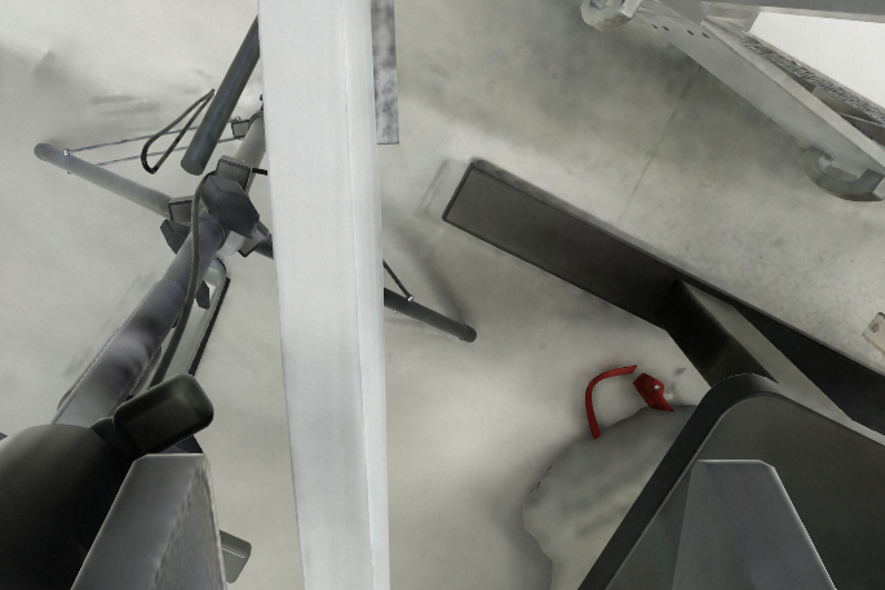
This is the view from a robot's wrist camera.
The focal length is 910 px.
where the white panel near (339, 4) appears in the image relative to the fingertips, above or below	Above
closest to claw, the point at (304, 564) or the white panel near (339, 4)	The point at (304, 564)
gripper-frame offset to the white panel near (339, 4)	Left 1.2 cm, up 4.3 cm and forward 3.1 cm
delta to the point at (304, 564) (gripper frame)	Left 1.8 cm, down 2.3 cm and forward 1.7 cm
